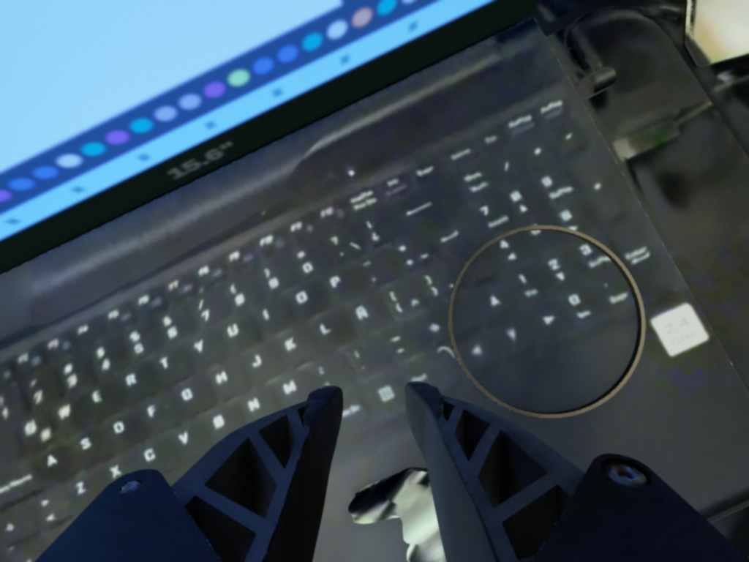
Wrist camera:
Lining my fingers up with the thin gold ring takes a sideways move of 10.9 cm to the right.
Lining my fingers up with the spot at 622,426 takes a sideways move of 11.0 cm to the right.
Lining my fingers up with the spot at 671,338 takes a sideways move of 13.3 cm to the right.
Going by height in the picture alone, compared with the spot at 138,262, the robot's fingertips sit lower.
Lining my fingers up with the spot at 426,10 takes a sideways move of 2.2 cm to the right.
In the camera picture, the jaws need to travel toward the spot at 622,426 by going down.
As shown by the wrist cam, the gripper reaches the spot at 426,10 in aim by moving up.
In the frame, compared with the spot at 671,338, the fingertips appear lower.
